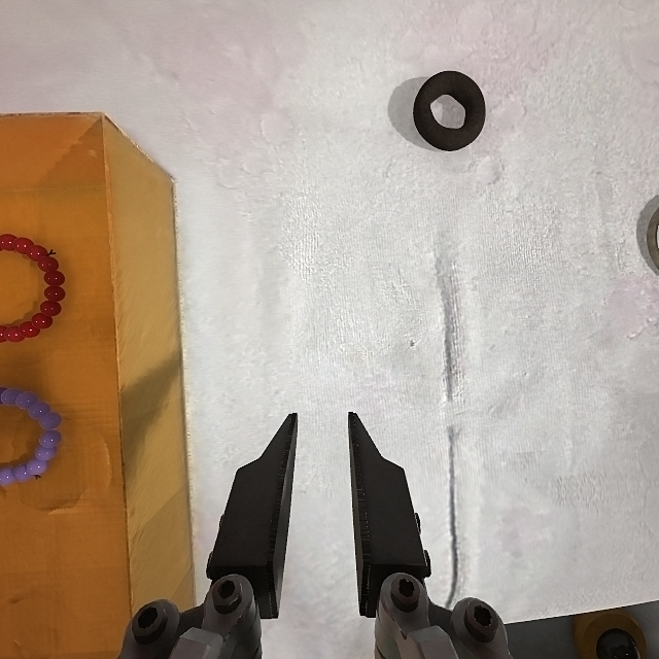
Question: Checking alignment with the dark hair tie near [435, 91]: does the arm go left or right?
Answer: Right

Question: Is the purple bead bracelet near [20, 474] positioned less than 48 centimeters from the arm's fingertips?
Answer: Yes

Question: From this vantage point, how far off is the red bead bracelet near [50, 272]? Measure in cm.
Answer: 20.0 centimeters

Question: How far ahead of the fingertips, along the gripper's axis, is the dark hair tie near [435, 91]? Measure in cm.
Answer: 15.4 centimeters

Question: Is pixel [493, 41] beyond where the jaws end up after a 41 centimeters advance along their pointing direction?
Answer: No

